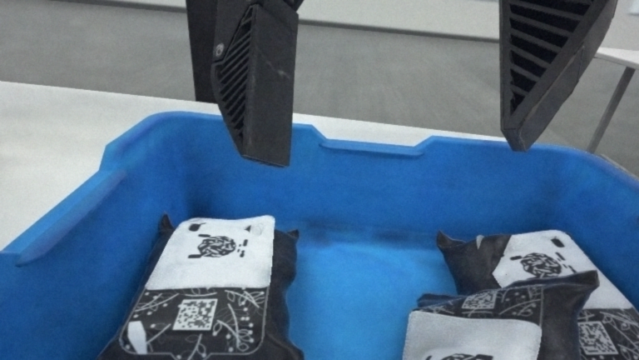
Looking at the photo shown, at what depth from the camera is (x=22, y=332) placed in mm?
133

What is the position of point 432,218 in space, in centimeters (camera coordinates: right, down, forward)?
(8.8, 3.0, 28.2)

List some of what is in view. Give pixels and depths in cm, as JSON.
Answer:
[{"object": "white table", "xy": [633, 62], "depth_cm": 150.1}]

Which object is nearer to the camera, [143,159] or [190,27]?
[143,159]

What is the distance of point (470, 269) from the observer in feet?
0.730

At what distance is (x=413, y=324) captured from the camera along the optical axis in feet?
0.536

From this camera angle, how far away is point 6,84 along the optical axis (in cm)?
52.7

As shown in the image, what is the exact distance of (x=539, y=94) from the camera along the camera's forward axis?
0.267ft

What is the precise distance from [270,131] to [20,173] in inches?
11.89

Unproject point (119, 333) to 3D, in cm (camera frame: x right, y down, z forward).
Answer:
(-7.9, 6.1, 14.3)

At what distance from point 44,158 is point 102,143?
54mm

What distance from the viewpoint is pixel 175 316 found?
0.477 ft

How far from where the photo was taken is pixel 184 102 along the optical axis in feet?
1.718

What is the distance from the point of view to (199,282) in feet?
0.530

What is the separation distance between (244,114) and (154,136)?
5.07 inches

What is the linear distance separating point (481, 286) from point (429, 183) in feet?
0.290

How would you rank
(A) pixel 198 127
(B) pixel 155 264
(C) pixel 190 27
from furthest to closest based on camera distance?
(C) pixel 190 27, (A) pixel 198 127, (B) pixel 155 264

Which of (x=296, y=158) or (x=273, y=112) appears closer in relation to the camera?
(x=273, y=112)
